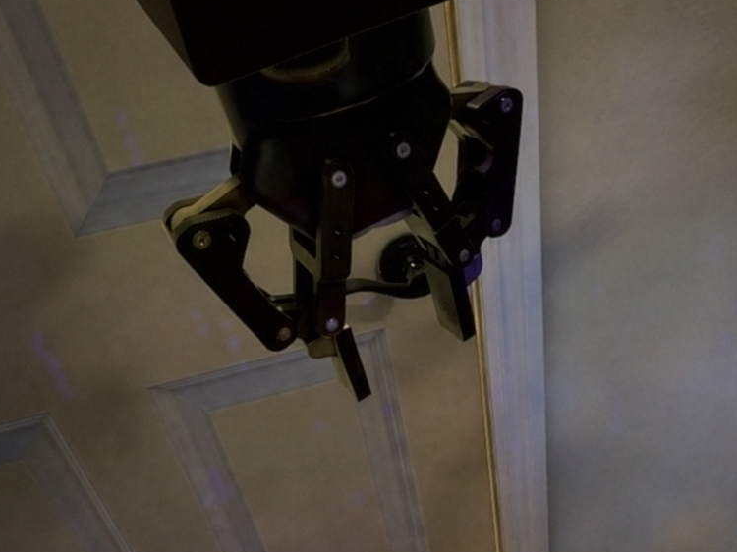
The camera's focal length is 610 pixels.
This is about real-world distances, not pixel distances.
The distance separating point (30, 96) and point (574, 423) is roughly 68.4 centimetres.
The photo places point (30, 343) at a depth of 58.9 centimetres.
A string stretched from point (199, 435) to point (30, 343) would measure 19.7 centimetres.
